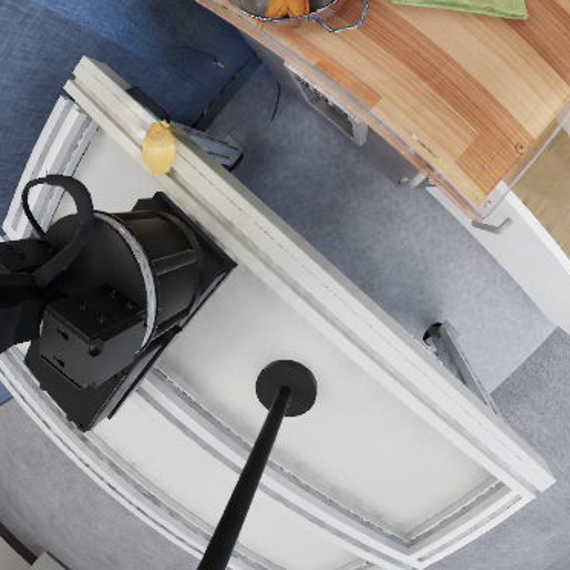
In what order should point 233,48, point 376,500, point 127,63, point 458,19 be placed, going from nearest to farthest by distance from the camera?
point 458,19, point 376,500, point 127,63, point 233,48

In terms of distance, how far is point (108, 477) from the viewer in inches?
15.70

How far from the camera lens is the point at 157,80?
0.532 metres

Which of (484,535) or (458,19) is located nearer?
(458,19)

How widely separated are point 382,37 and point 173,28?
0.405 meters

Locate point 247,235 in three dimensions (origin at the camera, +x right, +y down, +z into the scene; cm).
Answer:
(-2.9, -3.8, 27.9)

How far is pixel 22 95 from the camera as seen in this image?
32.7 centimetres

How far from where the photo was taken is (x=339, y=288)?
0.899ft

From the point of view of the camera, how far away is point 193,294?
256 millimetres

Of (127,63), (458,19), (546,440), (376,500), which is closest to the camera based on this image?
(458,19)

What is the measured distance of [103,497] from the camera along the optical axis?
1.287 meters

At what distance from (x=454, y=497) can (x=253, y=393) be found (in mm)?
270

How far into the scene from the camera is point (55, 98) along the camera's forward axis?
0.381 meters

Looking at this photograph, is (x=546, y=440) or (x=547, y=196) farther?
(x=546, y=440)

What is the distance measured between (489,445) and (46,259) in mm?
377

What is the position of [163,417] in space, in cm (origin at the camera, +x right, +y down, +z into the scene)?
(-12.6, 13.7, 34.5)

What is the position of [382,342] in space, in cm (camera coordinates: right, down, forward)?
(7.6, 4.6, 27.7)

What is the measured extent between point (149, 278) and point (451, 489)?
39.0 cm

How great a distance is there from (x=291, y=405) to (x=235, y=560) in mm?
289

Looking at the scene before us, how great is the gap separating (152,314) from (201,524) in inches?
15.78

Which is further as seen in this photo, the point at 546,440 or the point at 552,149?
the point at 546,440

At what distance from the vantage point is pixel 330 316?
0.289m

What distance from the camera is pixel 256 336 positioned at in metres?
0.343
